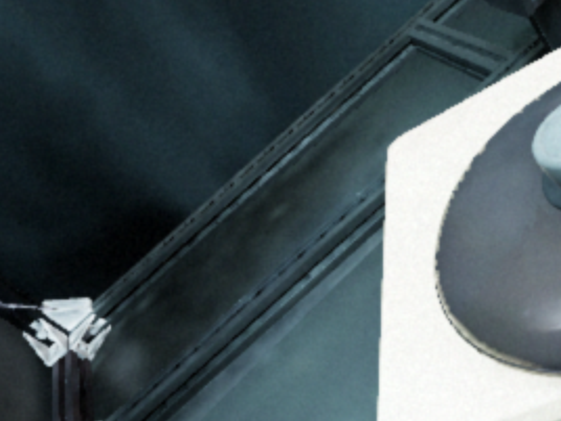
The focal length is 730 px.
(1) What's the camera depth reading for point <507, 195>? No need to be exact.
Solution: I'd say 20 centimetres.
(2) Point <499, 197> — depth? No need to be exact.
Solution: Estimated at 20 centimetres.
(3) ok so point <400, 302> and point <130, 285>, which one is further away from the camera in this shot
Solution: Point <130, 285> is farther.
